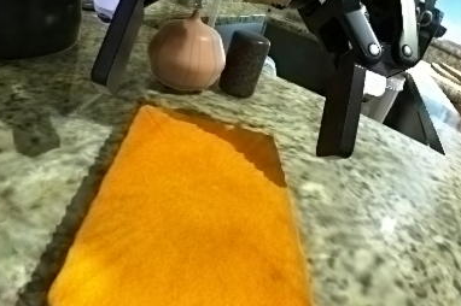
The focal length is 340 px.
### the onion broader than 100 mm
no

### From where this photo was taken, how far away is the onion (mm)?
about 220 mm

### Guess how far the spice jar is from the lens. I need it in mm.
about 239 mm

